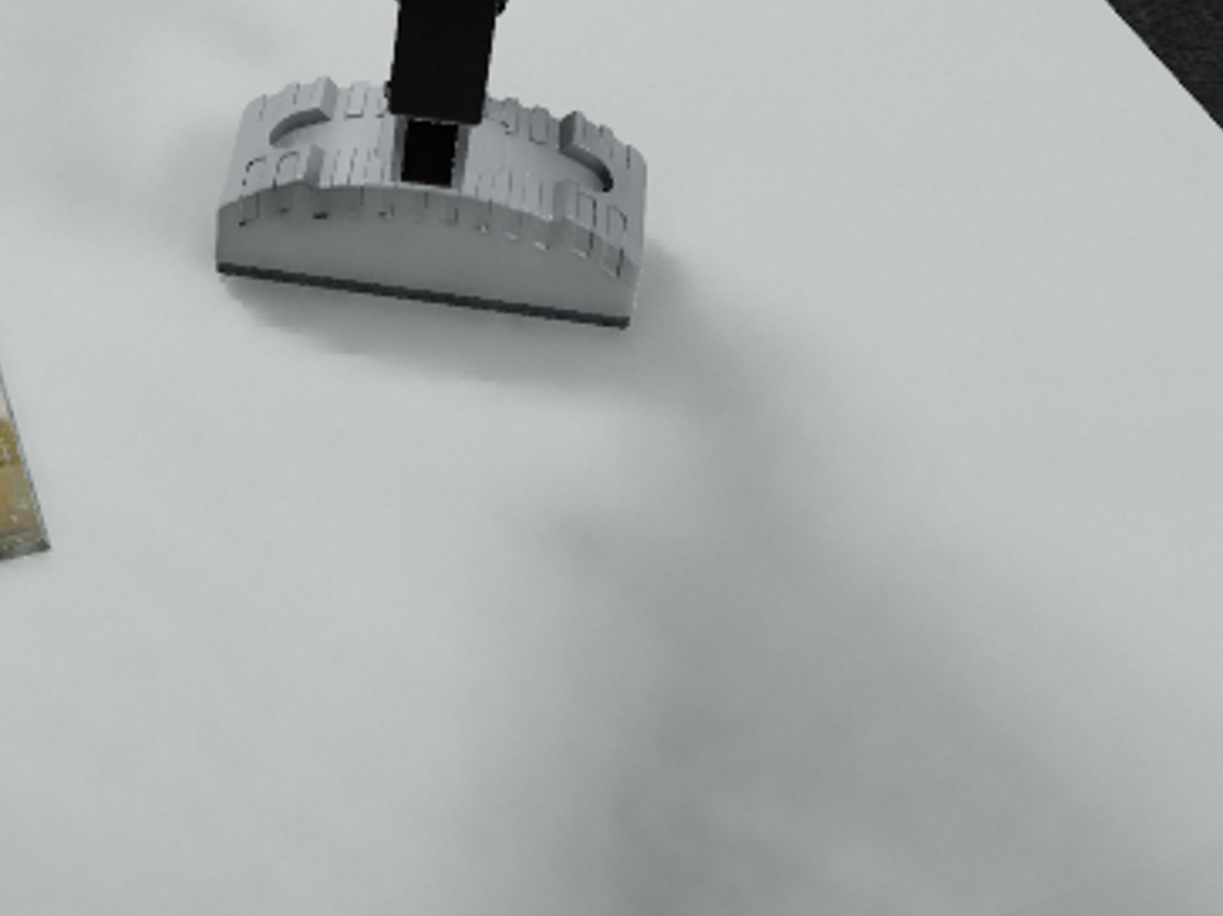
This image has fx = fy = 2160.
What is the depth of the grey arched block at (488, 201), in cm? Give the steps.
Physical span ~ 13.5 cm
Edges: (229, 166), (642, 222)
Span in the image = sqrt((642 - 229)**2 + (222 - 166)**2) = 417 px
Depth = focal length * physical span / span in the image = 2160 * 13.5 / 417 = 69.9 cm
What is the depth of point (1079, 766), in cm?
61.0
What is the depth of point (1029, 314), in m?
0.746
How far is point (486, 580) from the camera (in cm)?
63.3
